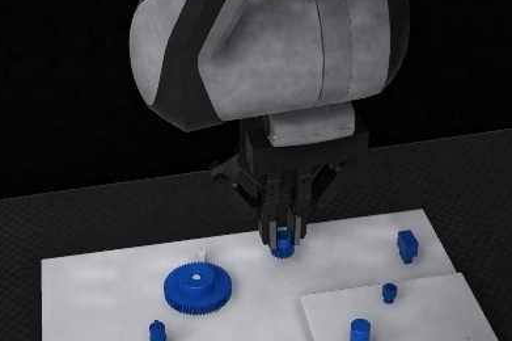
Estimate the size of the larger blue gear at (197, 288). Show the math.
Actual size: about 6.2 cm
Endpoints: (163, 288), (231, 288)
Apparent size = 231 - 163 = 68 px
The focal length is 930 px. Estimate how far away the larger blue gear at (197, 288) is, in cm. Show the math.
Distance = focal length * actual size / apparent size = 930 * 6.2 / 68 = 84.8 cm
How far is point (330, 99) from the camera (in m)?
0.606
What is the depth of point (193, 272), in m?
0.846
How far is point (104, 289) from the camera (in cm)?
86.3
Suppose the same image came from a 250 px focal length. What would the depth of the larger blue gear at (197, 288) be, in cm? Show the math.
Distance = focal length * actual size / apparent size = 250 * 6.2 / 68 = 22.8 cm
